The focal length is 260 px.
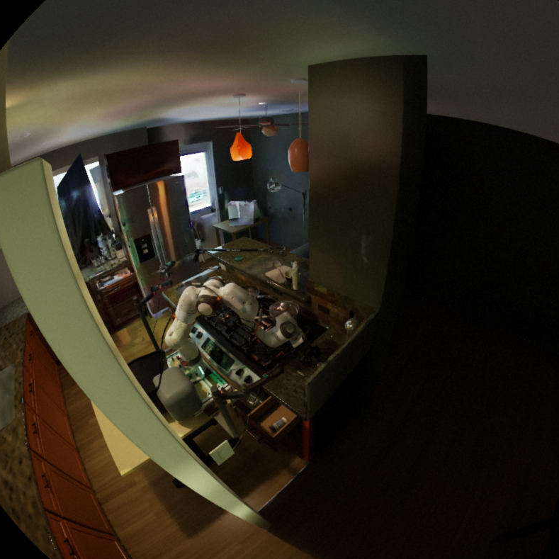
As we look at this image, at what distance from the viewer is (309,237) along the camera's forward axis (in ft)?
5.019

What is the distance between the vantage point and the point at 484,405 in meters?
1.757

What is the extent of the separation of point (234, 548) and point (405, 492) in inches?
50.93

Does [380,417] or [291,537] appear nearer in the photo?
[291,537]

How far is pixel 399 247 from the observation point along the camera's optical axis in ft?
3.717

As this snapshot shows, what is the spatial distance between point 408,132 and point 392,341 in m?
2.393

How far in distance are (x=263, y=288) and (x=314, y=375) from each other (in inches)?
45.61

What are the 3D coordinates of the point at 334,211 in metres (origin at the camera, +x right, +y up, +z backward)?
(0.289, 0.361, -1.323)

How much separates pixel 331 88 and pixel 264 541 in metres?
2.727

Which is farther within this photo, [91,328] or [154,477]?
[154,477]

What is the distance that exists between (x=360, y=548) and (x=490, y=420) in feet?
5.385

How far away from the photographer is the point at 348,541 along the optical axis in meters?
1.067

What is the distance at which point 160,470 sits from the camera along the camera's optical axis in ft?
5.184

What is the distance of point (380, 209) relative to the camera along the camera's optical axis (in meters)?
1.125

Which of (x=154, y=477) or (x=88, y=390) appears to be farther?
(x=154, y=477)

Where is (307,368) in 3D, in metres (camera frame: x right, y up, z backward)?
(0.151, -0.506, -1.411)

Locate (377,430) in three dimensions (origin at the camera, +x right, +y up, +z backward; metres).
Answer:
(0.805, -1.282, -1.829)

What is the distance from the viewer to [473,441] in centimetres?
149.1

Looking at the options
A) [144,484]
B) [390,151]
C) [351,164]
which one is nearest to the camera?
[390,151]

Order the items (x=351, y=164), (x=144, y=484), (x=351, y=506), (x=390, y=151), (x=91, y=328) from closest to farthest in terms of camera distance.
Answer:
(x=91, y=328)
(x=390, y=151)
(x=351, y=164)
(x=351, y=506)
(x=144, y=484)

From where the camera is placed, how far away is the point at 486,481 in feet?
3.747

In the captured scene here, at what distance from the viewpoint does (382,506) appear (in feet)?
4.123

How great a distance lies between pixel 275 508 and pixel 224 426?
0.894 metres
